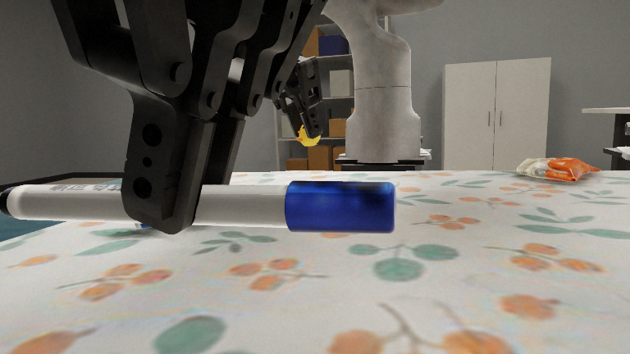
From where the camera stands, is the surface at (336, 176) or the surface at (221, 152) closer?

surface at (221, 152)

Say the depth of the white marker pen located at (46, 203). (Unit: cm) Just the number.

13.7

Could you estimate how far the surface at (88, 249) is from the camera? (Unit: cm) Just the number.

29.7

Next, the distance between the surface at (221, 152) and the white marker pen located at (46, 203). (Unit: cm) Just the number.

6.8

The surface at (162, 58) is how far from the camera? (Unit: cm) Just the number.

8.0

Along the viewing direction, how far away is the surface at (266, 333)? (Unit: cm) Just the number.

17.2

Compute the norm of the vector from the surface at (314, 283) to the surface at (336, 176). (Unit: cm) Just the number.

37.5

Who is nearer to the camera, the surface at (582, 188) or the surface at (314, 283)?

surface at (314, 283)

